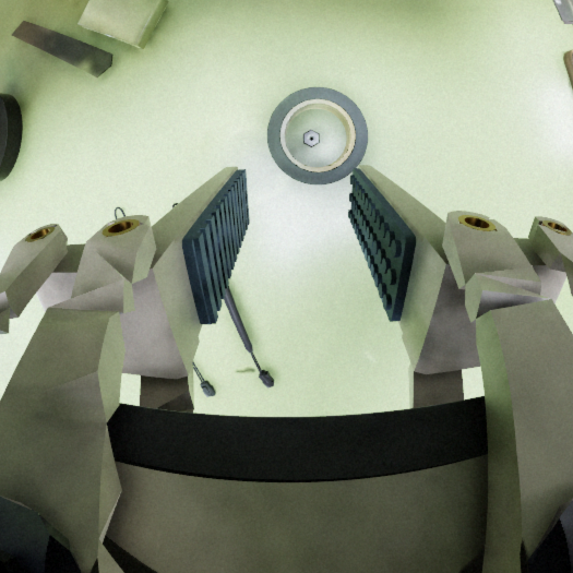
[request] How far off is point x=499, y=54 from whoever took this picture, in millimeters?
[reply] Approx. 137 mm
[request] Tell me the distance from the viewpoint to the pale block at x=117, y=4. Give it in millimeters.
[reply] Approx. 125 mm
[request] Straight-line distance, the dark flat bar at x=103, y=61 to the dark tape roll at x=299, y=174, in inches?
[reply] Approx. 6.7 in
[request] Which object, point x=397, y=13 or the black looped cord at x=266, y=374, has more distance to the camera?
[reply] The black looped cord at x=266, y=374
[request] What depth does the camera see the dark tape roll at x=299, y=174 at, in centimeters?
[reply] Approx. 16.5 cm
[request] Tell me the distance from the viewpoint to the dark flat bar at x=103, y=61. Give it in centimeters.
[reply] Approx. 15.0 cm
